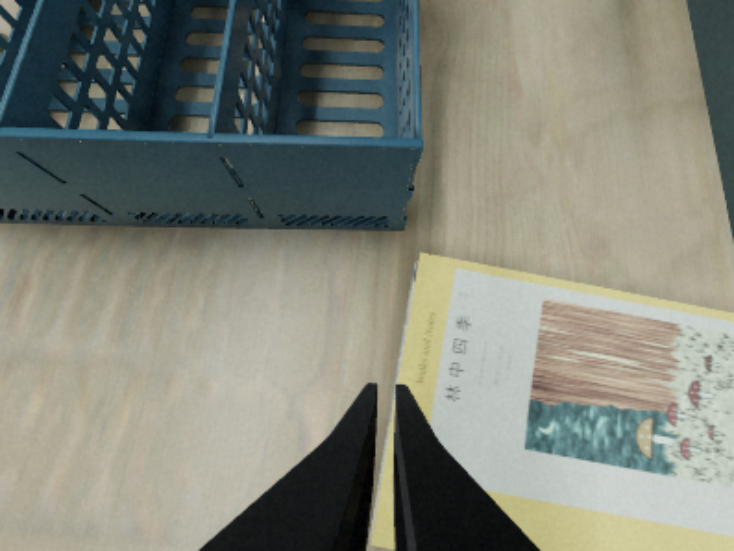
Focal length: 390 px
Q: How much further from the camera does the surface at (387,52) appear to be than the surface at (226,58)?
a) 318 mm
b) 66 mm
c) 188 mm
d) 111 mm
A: d
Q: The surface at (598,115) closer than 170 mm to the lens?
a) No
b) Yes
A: a
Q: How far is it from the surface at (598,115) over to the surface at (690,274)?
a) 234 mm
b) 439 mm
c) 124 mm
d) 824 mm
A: c
